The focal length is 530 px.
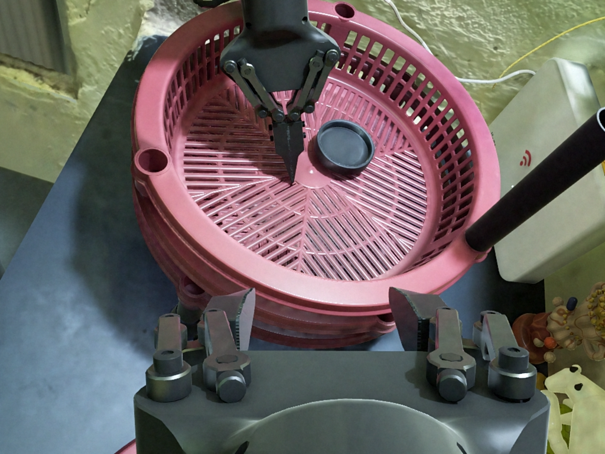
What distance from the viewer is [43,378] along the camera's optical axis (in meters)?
0.45

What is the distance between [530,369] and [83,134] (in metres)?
0.55

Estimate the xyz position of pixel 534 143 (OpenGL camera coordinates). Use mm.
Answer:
(258, 93, -593)

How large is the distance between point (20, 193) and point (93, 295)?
521mm

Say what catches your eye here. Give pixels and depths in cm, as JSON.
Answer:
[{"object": "pink plastic basket", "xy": [240, 265], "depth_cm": 35.7}, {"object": "black round cap", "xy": [351, 143], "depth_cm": 49.9}, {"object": "dark tube", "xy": [547, 186], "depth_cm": 33.6}]

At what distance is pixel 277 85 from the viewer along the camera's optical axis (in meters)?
0.42

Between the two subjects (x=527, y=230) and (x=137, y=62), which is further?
(x=137, y=62)

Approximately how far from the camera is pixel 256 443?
0.09m

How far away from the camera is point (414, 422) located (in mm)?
89

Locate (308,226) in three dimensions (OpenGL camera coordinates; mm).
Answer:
(5, 0, -458)

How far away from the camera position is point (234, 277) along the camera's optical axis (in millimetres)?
360

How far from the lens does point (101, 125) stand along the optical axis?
583mm

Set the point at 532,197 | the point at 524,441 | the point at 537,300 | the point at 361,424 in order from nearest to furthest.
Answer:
the point at 361,424, the point at 524,441, the point at 532,197, the point at 537,300

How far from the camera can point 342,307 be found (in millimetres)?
365

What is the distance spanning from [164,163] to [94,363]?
199mm

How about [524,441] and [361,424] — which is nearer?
[361,424]

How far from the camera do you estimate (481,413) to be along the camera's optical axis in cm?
11.2

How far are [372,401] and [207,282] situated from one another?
30.7 centimetres
